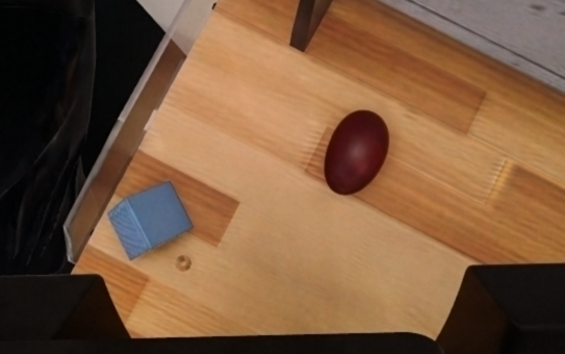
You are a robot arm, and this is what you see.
* **range to point column 458, row 169:** 22.9 cm
* **the blue block seen at column 134, row 220 distance from lens:** 20.9 cm
* **farther of point column 33, row 148 and the dark red egg seen at column 349, row 146:** Point column 33, row 148
* **distance between the blue block seen at column 134, row 220 and point column 368, row 249:** 12.6 cm
